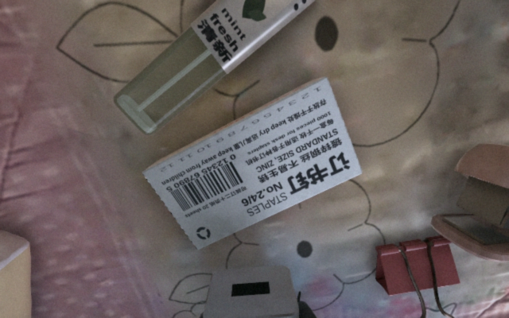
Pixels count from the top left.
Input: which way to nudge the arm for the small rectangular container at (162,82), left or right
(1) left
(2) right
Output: 1
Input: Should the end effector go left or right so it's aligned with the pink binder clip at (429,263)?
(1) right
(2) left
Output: 1
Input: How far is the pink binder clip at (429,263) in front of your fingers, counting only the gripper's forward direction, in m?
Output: 0.014 meters.
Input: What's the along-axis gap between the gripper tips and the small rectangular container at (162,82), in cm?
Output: 0.9 centimeters.
